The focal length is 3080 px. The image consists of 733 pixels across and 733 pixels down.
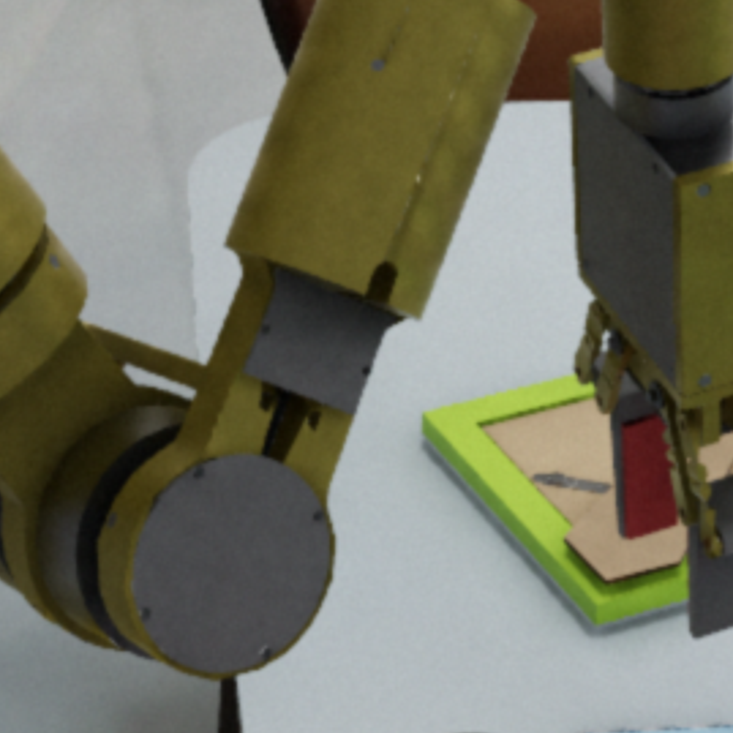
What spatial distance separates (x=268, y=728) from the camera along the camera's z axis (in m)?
1.279

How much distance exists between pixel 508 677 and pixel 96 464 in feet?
1.253

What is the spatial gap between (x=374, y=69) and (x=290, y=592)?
16.7 centimetres

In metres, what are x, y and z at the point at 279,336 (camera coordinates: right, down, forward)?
(-0.027, -0.009, 0.952)

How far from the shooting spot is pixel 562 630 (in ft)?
4.391

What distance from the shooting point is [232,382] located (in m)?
0.949

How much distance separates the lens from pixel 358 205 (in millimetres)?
938

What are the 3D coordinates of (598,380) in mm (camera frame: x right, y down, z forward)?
(86, 5, 1149)

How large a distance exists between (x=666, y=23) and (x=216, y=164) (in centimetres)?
71.9

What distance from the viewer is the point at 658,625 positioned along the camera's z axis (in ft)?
4.404

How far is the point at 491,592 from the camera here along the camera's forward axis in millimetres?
1361

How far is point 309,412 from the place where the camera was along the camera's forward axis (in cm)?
96.4

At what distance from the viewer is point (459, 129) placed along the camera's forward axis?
37.32 inches

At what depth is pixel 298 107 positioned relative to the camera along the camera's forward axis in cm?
95.0

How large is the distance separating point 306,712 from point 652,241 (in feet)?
1.094

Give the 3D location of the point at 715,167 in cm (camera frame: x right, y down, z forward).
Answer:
(11.5, -6.5, 101.0)
